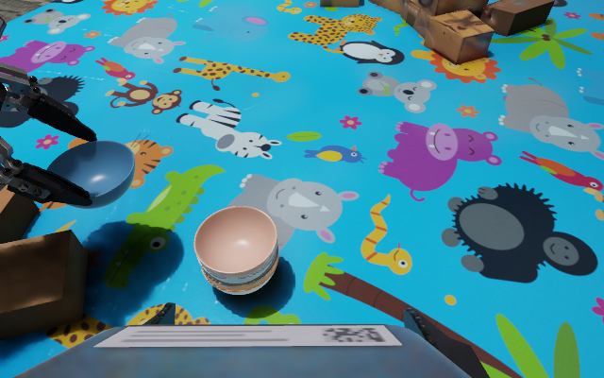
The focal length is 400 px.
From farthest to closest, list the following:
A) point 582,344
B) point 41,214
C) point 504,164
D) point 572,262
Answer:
point 504,164 > point 41,214 > point 572,262 > point 582,344

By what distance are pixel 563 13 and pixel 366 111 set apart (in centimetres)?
56.4

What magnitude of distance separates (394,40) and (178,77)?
1.345 ft

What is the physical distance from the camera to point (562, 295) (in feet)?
1.362

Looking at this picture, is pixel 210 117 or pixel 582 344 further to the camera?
pixel 210 117

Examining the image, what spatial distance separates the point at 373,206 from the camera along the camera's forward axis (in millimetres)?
497

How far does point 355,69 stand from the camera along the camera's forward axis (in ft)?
2.333

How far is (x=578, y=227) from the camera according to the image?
474mm

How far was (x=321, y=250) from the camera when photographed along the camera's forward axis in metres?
0.454

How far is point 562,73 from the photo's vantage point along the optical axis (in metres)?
0.699

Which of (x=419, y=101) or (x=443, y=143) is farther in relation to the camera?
(x=419, y=101)

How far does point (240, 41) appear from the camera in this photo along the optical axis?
783 mm

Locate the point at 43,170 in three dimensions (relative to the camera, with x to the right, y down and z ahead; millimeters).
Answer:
(-198, -14, 310)

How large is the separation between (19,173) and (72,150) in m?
0.096

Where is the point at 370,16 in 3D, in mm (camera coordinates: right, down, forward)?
(144, -362, 852)

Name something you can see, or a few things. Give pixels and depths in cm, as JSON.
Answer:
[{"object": "brown block", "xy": [443, 34], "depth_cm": 71.7}]

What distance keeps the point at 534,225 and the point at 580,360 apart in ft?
0.513

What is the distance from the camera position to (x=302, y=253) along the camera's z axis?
0.451 metres
